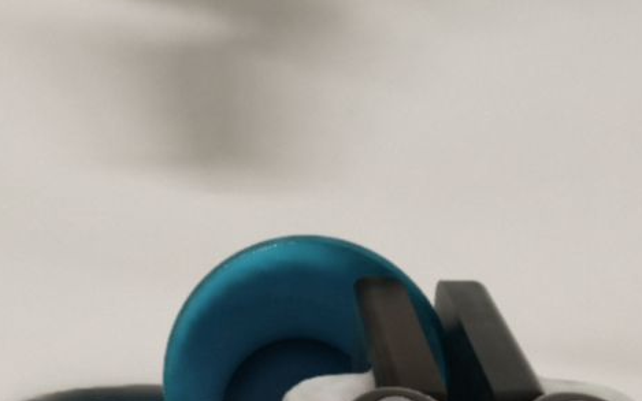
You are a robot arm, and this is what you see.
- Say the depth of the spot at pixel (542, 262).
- around 286 mm
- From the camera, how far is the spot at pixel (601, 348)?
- around 351 mm
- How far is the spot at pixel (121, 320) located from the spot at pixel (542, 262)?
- around 111 mm
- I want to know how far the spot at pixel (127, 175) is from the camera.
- around 230 mm
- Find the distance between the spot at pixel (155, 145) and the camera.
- around 219 mm
